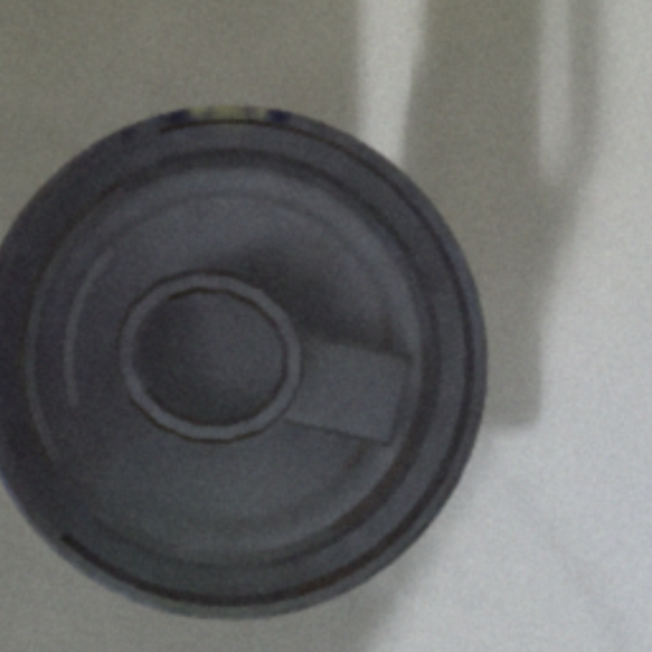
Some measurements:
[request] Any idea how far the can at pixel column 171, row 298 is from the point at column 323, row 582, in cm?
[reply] 3.4 cm.
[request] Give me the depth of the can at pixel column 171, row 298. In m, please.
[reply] 0.167 m.
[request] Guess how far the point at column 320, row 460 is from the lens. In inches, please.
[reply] 6.8 in.
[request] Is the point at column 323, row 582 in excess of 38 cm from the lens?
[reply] No.
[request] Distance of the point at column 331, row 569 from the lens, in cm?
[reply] 17.2 cm.
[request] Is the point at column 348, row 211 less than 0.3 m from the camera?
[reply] Yes.
